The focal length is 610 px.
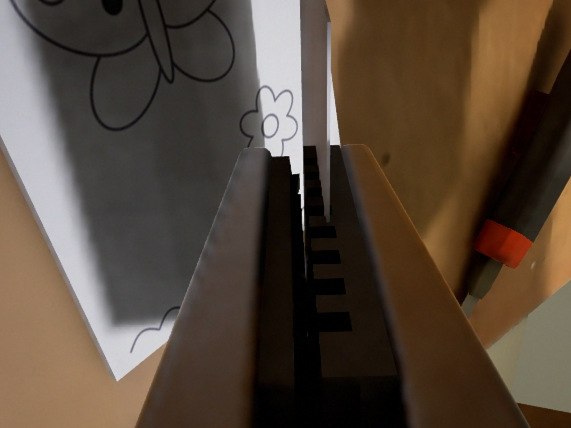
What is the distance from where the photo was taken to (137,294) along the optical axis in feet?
0.47

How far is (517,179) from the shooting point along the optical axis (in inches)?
11.32

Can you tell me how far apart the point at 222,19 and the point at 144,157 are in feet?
0.12

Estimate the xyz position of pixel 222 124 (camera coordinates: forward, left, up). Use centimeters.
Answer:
(14.9, 1.5, 2.2)

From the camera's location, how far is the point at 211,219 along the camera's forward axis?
0.15 m

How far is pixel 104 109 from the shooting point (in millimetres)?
124

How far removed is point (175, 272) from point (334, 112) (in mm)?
68

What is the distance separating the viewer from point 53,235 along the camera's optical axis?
0.405 feet

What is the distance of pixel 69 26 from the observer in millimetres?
114

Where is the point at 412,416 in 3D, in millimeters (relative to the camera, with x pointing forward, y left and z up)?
(30, -6, -10)

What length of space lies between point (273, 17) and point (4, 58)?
0.07m

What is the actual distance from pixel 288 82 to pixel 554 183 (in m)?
0.18

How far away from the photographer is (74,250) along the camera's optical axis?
0.13 metres

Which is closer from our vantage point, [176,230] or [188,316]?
[188,316]

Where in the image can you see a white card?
(327,31)

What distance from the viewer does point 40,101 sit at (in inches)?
4.49

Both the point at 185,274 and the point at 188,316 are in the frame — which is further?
the point at 185,274

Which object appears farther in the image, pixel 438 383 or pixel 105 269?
pixel 105 269
